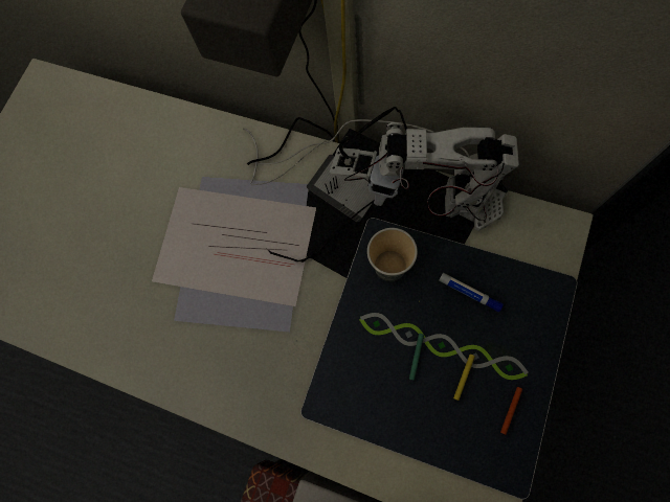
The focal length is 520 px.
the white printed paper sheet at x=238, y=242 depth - 98cm
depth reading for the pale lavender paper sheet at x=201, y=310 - 95cm
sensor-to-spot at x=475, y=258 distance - 94cm
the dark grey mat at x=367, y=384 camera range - 89cm
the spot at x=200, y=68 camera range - 112cm
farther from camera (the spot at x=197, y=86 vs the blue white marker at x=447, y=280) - The spot at x=197, y=86
